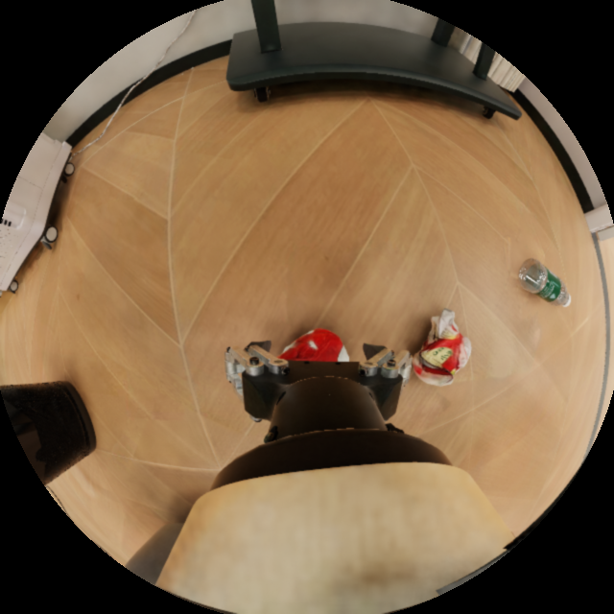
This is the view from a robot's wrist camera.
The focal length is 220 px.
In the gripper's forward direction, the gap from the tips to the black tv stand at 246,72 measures 1.8 cm.
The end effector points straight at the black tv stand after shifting 11.2 cm to the left and 42.5 cm up.
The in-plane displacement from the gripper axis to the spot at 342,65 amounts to 4.8 cm to the right and 43.7 cm up.
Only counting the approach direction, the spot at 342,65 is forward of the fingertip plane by 2.0 cm.
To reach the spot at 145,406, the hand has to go left.
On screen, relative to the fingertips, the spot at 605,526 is lower.
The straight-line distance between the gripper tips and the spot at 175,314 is 20.0 cm.
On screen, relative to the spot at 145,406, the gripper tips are higher.
